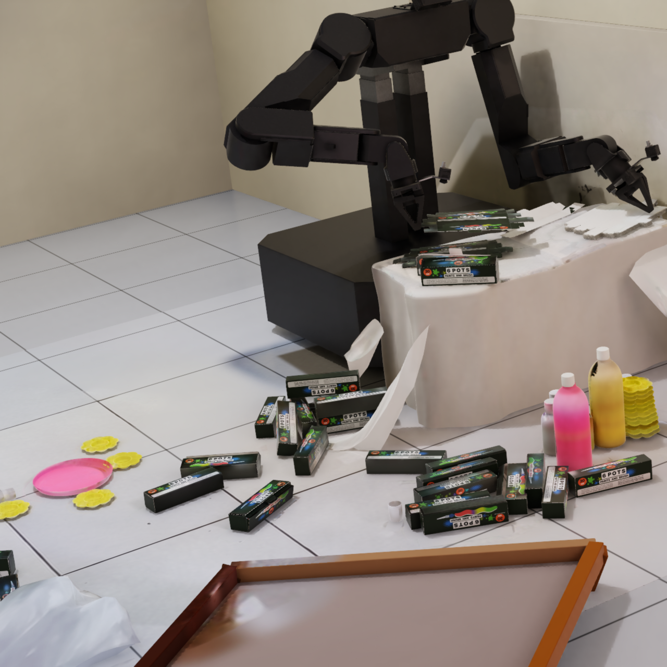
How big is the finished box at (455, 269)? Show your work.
Actual size: about 16.6 cm
Endpoints: (420, 271), (498, 268)
Size in the image = sqrt((498 - 420)^2 + (271 - 268)^2) = 78 px
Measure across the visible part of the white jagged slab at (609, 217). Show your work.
Actual size: about 21.6 cm
Endpoints: (568, 224), (662, 210)
Size in the image = sqrt((662 - 568)^2 + (224 - 210)^2) = 95 px
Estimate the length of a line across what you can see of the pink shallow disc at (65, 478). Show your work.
Actual size: about 16.8 cm
Endpoints: (33, 485), (112, 469)
Size in the image = sqrt((112 - 33)^2 + (485 - 469)^2) = 81 px
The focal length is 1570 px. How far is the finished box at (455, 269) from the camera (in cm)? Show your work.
Distance from the camera = focal length * actual size / size in the image = 1570 * 16.6 / 78 = 334.1 cm
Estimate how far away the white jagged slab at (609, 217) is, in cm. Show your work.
Distance from the camera = focal length * actual size / size in the image = 1570 * 21.6 / 95 = 357.0 cm
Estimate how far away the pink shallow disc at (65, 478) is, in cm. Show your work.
Distance from the camera = focal length * actual size / size in the image = 1570 * 16.8 / 81 = 325.6 cm
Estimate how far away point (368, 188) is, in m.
4.772
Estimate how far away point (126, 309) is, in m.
4.434
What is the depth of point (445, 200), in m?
4.210
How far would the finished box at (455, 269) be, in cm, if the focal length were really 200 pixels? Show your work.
Distance from the camera = focal length * actual size / size in the image = 200 * 16.6 / 78 = 42.6 cm
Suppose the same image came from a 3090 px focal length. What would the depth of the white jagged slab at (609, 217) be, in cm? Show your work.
Distance from the camera = focal length * actual size / size in the image = 3090 * 21.6 / 95 = 702.6 cm
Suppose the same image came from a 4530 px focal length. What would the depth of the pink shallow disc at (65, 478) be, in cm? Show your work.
Distance from the camera = focal length * actual size / size in the image = 4530 * 16.8 / 81 = 939.6 cm
